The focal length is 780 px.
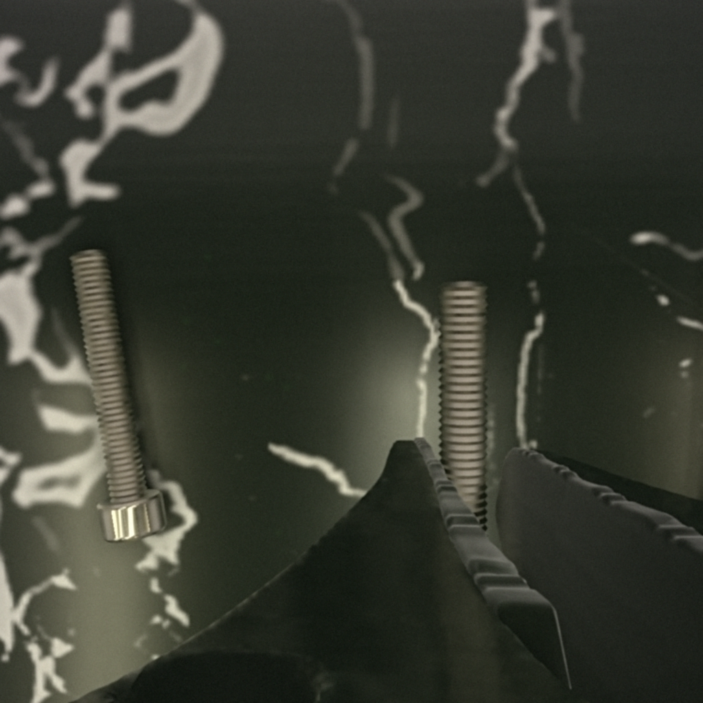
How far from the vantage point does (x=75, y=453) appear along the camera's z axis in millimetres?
131

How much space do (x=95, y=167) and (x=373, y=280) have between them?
49 mm

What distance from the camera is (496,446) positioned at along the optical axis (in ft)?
0.432

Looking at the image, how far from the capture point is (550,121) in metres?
0.127

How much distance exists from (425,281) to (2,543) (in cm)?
8.4

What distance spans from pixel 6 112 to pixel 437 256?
7.3 cm

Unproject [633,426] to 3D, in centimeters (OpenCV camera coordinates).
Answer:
(4.7, 1.3, 13.2)

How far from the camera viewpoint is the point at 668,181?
12.8 centimetres

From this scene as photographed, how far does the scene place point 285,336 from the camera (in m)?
0.129

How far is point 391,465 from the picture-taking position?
0.074 meters

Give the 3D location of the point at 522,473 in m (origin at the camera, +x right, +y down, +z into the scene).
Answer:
(0.018, 0.013, 0.084)

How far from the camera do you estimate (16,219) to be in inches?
5.00

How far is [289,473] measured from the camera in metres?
0.132

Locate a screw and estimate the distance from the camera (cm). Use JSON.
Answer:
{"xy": [456, 410], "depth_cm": 9.2}

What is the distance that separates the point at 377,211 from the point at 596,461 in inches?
2.20
